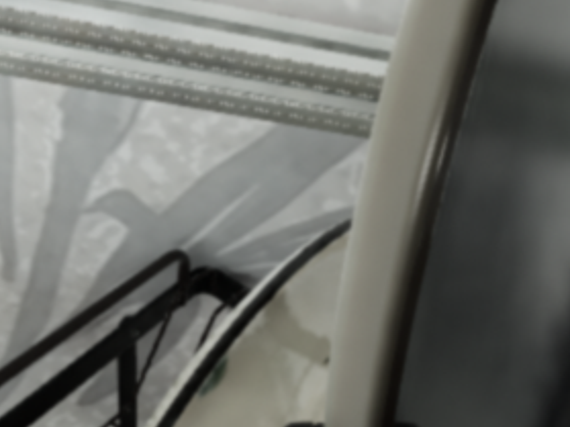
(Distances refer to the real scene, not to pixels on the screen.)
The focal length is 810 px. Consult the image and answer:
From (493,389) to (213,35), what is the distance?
194 millimetres

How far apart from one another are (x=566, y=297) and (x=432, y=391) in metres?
0.07

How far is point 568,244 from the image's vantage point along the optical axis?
159 millimetres

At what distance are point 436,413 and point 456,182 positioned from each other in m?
0.04

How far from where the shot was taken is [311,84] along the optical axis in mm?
303

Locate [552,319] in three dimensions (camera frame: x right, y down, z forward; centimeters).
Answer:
(5.5, 2.2, 16.5)

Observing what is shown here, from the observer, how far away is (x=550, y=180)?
0.13 meters

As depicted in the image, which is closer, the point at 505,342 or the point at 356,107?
the point at 505,342

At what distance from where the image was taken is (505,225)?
0.395 ft

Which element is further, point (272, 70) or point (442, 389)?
point (272, 70)

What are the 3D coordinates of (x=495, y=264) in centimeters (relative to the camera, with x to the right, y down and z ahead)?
(3.2, 0.8, 12.1)

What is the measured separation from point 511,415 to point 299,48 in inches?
7.09

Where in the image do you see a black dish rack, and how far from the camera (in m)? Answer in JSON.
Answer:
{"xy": [131, 327], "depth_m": 0.394}

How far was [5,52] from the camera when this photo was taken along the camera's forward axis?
302 mm

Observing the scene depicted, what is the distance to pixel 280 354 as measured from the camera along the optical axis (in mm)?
284

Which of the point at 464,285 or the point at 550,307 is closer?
the point at 464,285

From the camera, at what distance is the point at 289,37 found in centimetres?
31.6

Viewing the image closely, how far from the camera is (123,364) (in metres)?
0.41
